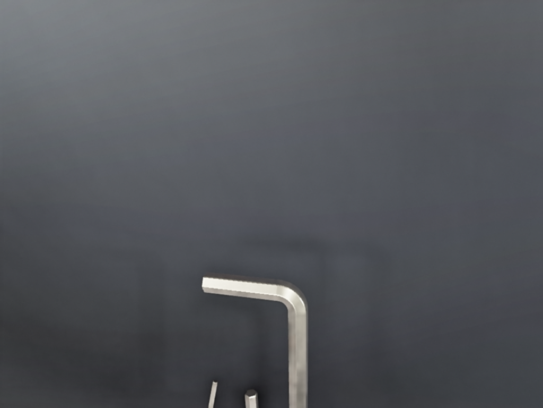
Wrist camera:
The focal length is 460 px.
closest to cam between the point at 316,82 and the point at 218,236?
the point at 316,82
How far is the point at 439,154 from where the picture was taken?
151 millimetres
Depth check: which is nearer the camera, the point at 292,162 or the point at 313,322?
the point at 292,162
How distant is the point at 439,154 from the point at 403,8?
46 millimetres
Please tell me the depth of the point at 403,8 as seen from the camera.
136 millimetres
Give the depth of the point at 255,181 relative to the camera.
162 millimetres
